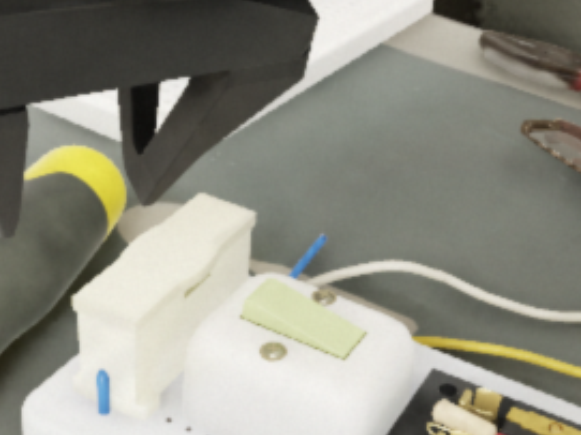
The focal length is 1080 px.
Q1. Which one is deeper in the image, the surface at (500,292) or the surface at (189,50)? Reply in plain English.
A1. In this photo, of the surface at (189,50) and the surface at (500,292), the more distant one is the surface at (500,292).

Q2. How far away from the viewer does the surface at (382,264) sit? (Unit: inches) Reply in plain English.
A2. The camera depth at the surface at (382,264) is 15.0 inches.

Q3. In three-dimensional space, how far apart are the surface at (221,3) and the surface at (26,208)? (Unit: inches) Reply in plain English.
A3. The distance from the surface at (221,3) to the surface at (26,208) is 6.8 inches.

Q4. What's the z-distance of the surface at (221,3) from the camera? (Unit: inches) Reply in plain English.
A4. The surface at (221,3) has a depth from the camera of 8.3 inches.

